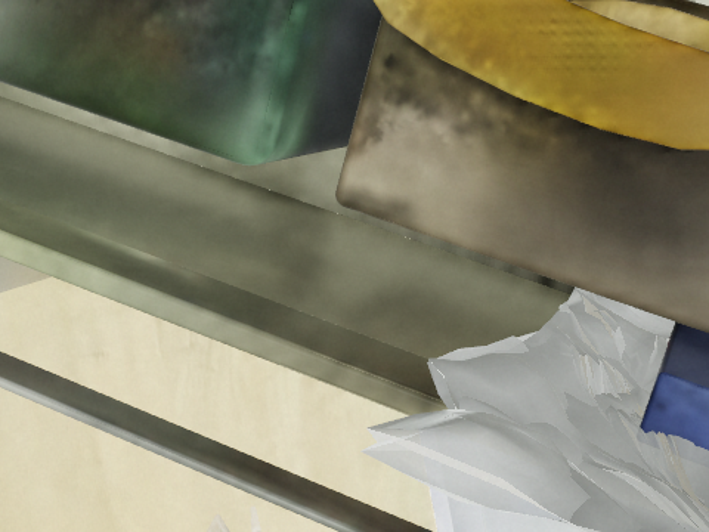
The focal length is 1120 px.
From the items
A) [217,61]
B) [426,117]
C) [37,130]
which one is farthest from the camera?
[37,130]

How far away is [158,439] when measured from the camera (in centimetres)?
23.7

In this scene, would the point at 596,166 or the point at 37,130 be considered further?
the point at 37,130

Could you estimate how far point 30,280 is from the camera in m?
0.397

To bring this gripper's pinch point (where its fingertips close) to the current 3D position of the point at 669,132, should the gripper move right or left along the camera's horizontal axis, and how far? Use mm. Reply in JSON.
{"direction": "right", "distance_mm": 50}

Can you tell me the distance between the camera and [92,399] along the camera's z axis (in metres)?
0.247

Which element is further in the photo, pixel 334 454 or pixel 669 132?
pixel 334 454

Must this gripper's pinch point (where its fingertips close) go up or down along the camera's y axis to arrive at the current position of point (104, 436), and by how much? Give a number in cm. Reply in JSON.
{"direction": "down", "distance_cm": 5.9}

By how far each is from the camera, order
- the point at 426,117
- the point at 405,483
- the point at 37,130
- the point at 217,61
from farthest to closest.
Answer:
the point at 405,483 > the point at 37,130 > the point at 217,61 > the point at 426,117

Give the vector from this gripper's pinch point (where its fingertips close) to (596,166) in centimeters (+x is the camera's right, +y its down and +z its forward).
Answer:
(3.3, -7.6, 14.0)

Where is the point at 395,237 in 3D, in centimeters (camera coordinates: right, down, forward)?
(1.7, -1.2, 45.6)

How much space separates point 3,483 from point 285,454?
20.6 centimetres

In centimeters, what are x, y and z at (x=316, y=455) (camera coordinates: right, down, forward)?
(-2.2, 11.1, 65.9)

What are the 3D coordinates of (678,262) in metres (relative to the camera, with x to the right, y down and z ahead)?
(0.091, -0.001, 0.311)

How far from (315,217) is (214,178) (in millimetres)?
51

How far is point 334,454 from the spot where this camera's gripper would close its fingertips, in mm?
486

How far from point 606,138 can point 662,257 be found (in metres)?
0.037

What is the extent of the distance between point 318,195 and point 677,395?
222 millimetres

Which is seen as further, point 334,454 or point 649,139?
point 334,454

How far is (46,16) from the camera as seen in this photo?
372 mm

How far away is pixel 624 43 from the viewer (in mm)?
297

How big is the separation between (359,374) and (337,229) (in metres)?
0.148

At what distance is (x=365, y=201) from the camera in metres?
0.340

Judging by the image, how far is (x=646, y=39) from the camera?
11.64 inches

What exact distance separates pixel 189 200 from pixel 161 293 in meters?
0.113

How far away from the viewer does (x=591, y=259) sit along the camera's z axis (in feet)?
1.048

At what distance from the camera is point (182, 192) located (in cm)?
43.5
